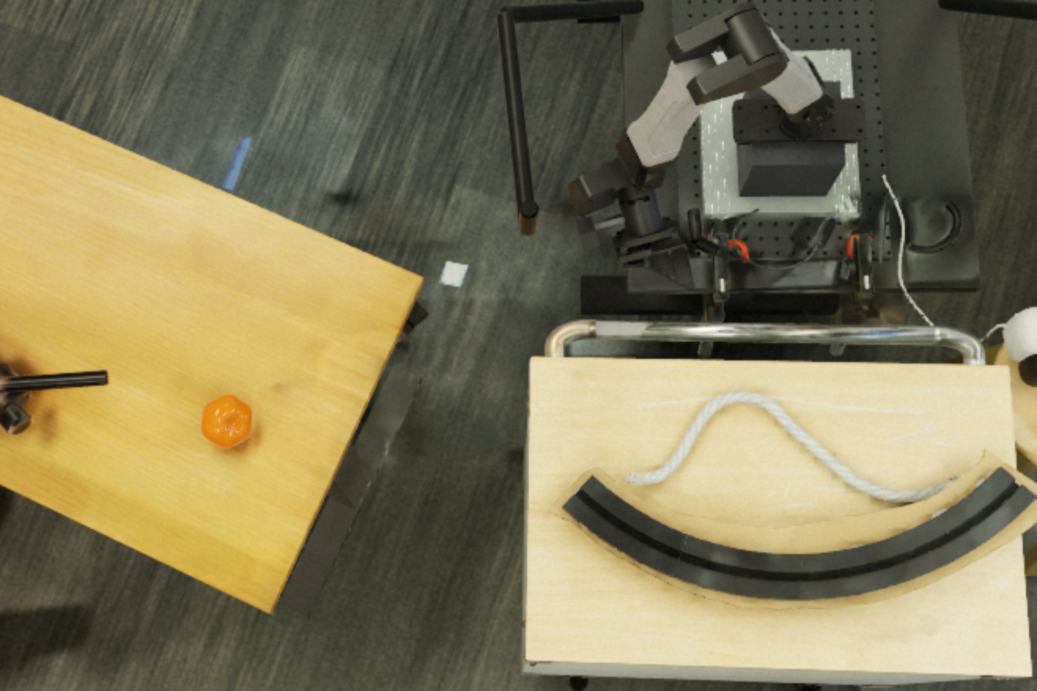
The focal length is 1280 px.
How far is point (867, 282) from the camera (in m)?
2.04
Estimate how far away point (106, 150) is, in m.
2.25
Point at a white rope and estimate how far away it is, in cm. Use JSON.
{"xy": [828, 461], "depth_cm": 185.8}
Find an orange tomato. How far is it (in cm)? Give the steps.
Location: (224, 411)
Opposite edges: (207, 440), (245, 403)
Span in pixels = √((245 - 207)² + (440 - 403)²) = 53 px
Actual span ≈ 8.4 cm
Distance from the camera = focal length × actual span / span in pixels = 1280 × 8.4 / 53 = 202.9 cm
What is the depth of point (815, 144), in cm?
196.6
